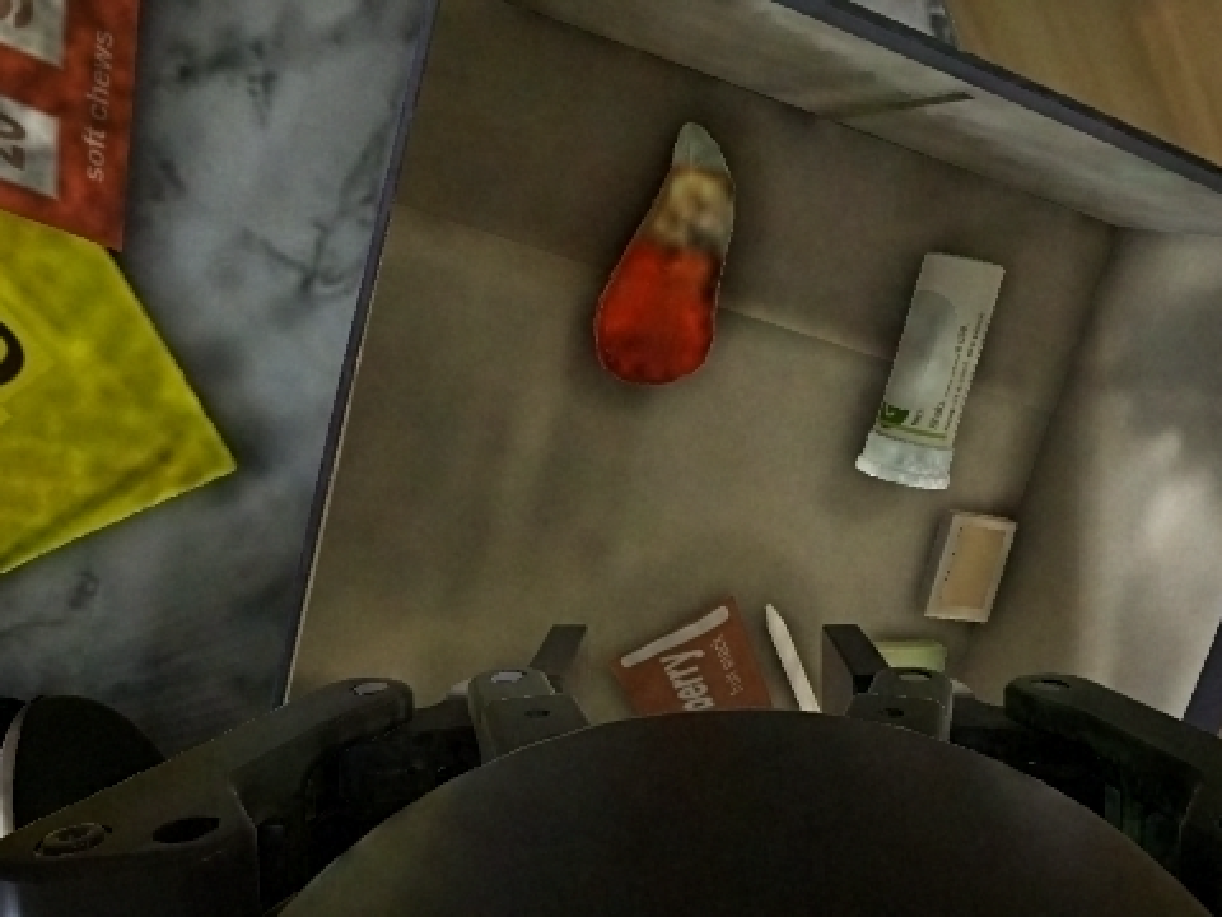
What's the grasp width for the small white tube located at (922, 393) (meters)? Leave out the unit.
0.027
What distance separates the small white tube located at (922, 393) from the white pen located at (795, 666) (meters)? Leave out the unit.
0.118
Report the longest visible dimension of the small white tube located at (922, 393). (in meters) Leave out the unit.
0.081
